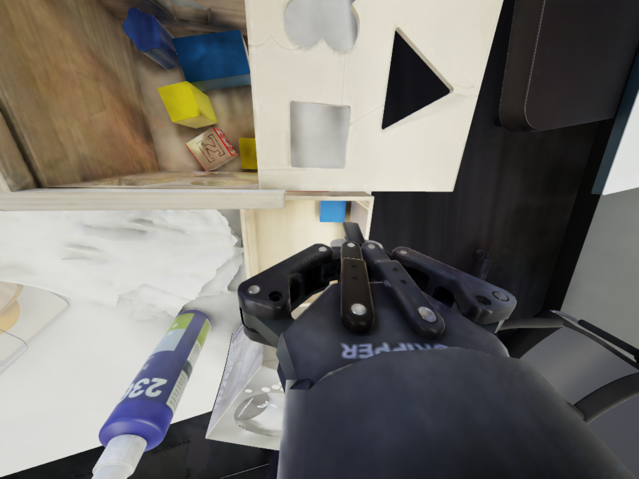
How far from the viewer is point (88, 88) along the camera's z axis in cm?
14.3

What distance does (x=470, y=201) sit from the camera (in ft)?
3.804

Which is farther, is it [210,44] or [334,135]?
[334,135]

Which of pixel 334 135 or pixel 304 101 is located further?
pixel 334 135

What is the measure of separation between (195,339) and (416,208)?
1.135 m

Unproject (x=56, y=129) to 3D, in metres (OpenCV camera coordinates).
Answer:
(-0.153, -0.064, 0.122)

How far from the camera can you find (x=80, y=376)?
1.033ft

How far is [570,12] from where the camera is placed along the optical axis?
4.07 inches

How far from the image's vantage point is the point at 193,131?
0.215m

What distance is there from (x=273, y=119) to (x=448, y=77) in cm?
10.4

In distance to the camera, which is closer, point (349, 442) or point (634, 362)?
point (349, 442)

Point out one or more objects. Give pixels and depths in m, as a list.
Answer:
- letter cube [216, 149]: 0.198 m
- yellow block [189, 113]: 0.170 m
- blue star block [160, 40]: 0.159 m
- blue spray bottle [149, 416]: 0.182 m

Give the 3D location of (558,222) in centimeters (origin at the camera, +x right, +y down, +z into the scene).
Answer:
(149.2, -10.7, 131.1)

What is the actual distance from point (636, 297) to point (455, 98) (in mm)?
1922

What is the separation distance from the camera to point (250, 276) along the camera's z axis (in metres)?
0.225

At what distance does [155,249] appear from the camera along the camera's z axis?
24.2 cm

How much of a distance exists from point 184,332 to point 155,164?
19.8 cm

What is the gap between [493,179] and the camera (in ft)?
3.711
